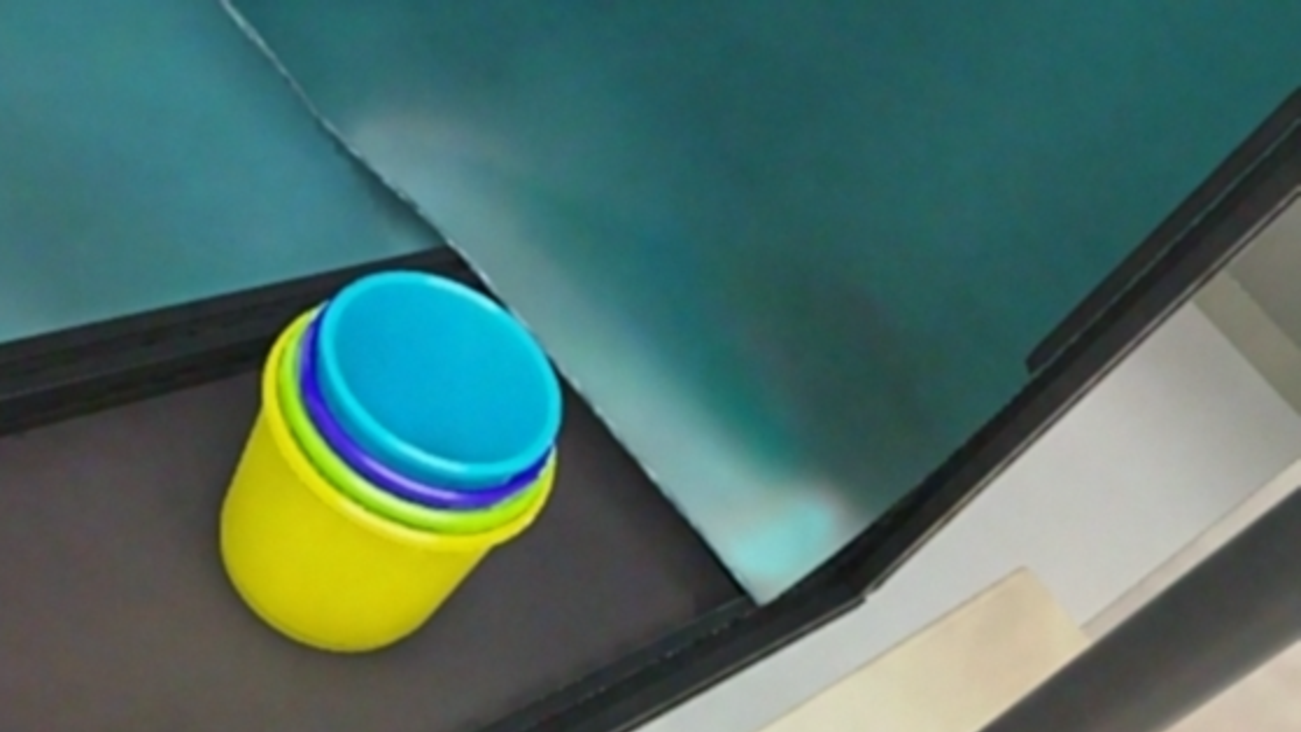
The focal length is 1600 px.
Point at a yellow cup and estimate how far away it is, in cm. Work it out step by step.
Location: (304, 539)
Opposite edges: (249, 442), (461, 579)
Size in the image = √((461 − 249)² + (579 − 442)²) = 252 px
Actual size ≈ 6.9 cm
Depth = focal length × actual size ÷ size in the image = 1600 × 6.9 ÷ 252 = 43.8 cm
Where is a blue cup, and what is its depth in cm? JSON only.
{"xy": [439, 411], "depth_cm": 47.1}
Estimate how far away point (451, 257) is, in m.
0.561
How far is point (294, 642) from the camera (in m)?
0.460
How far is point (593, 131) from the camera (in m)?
0.559
